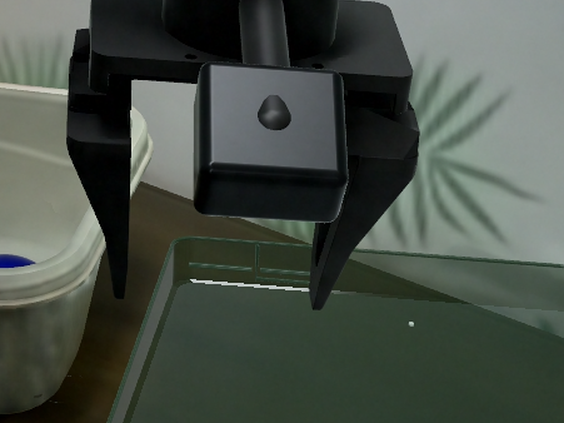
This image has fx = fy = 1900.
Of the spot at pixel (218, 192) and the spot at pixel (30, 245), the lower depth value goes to the spot at pixel (218, 192).
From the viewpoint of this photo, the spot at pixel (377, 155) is 0.608 metres away.
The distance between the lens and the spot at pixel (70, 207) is 0.859 metres.
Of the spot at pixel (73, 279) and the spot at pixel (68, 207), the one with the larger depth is the spot at pixel (68, 207).
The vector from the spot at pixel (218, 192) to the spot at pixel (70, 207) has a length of 0.340 metres.
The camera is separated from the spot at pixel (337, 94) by 0.543 metres.
